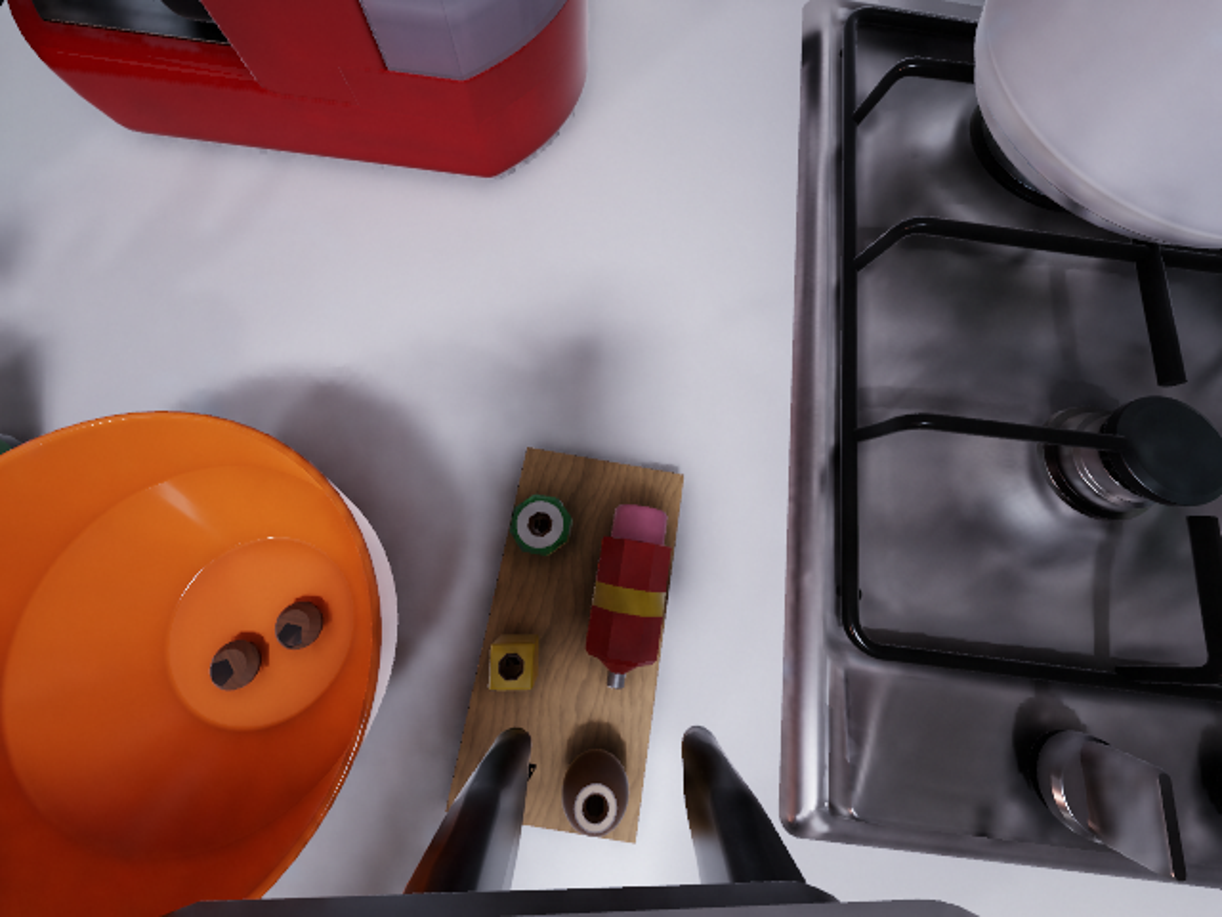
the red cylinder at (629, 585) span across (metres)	0.03
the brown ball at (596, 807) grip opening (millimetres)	24
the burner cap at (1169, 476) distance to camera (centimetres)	17
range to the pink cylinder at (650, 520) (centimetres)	16
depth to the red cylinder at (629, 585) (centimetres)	15
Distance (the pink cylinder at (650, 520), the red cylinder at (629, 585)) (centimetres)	3
